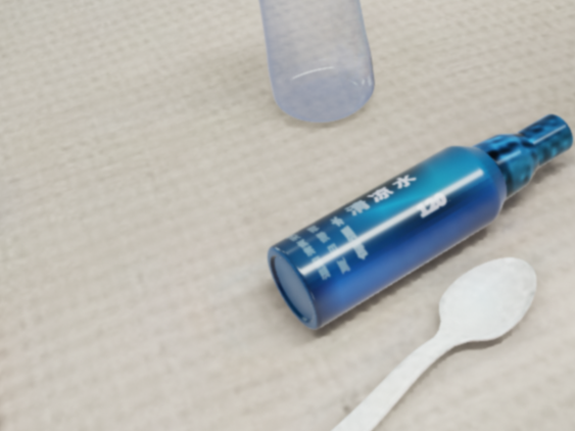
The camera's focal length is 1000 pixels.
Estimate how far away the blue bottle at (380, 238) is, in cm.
43.7
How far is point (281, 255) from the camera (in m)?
0.412
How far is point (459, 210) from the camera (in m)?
0.430
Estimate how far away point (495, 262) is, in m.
0.431
